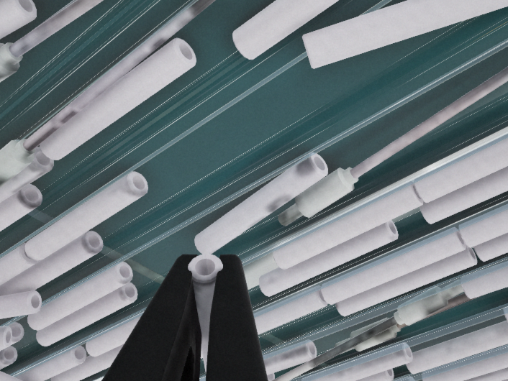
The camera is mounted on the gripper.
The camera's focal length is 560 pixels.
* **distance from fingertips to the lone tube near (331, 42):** 4.7 cm.
